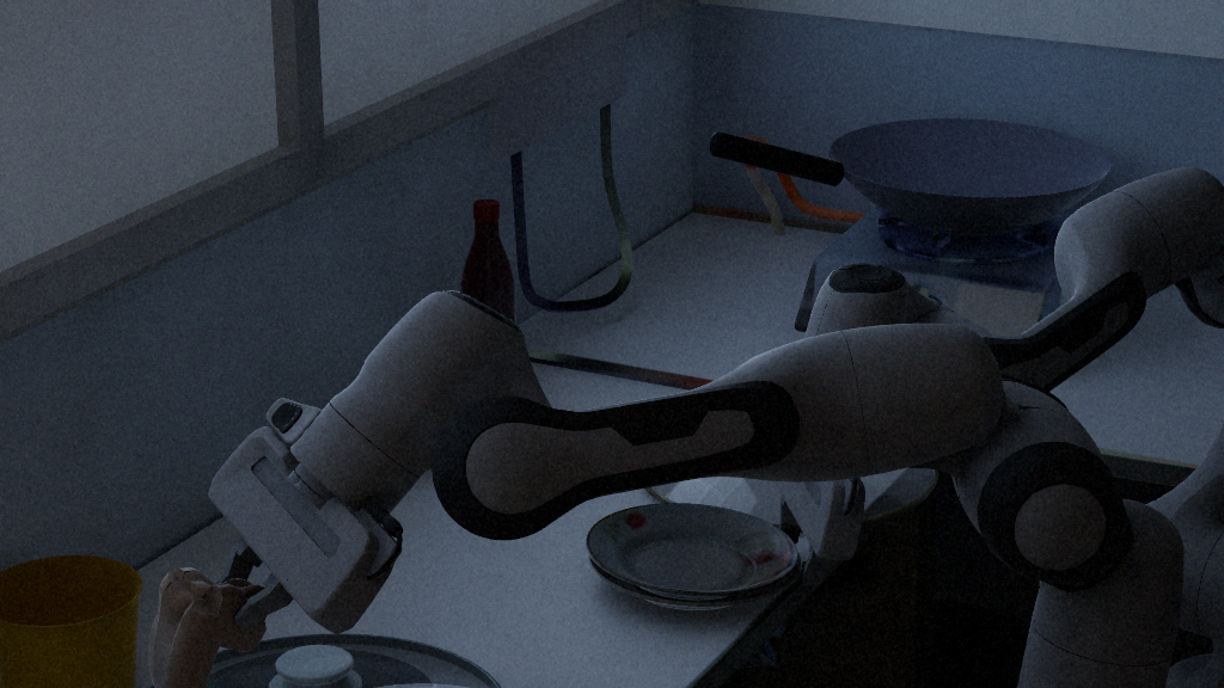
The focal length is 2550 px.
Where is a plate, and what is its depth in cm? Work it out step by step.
Position in the image: (637, 538)
Endpoints: (588, 551), (798, 551)
Span in the image = 798 - 588 = 210 px
Physical span ≈ 20.3 cm
Distance from the camera = focal length * physical span / span in the image = 2550 * 20.3 / 210 = 246.5 cm
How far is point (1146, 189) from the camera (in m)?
2.504
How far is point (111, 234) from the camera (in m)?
2.288
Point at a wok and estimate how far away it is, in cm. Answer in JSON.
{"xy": [993, 191], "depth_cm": 318.3}
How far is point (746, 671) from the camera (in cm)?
286.9
